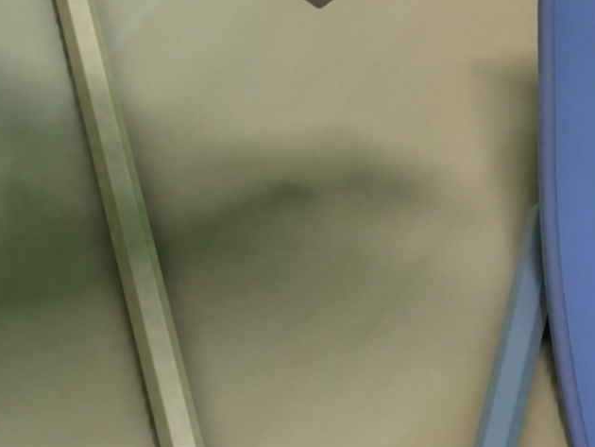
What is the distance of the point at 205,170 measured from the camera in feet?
2.470

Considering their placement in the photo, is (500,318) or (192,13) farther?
(192,13)

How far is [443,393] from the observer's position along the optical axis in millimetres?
710

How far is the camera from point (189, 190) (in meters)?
0.749

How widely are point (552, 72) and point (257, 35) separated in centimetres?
8.3

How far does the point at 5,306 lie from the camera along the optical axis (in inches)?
28.60

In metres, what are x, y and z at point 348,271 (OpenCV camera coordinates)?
(0.010, 0.010, 0.733)

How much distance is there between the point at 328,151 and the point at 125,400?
0.078m

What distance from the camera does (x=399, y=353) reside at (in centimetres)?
71.7

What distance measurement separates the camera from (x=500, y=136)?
760 millimetres

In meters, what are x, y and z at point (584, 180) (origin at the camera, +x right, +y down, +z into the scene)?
(0.056, -0.008, 0.722)

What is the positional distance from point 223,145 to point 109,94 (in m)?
0.026

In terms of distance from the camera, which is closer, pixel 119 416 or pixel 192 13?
pixel 119 416

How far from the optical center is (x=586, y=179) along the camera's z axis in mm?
722

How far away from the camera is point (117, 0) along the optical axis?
0.789m

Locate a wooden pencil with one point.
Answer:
(128, 223)

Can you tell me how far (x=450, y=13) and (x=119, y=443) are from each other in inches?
5.41

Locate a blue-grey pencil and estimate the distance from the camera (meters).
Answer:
(503, 382), 0.703 meters
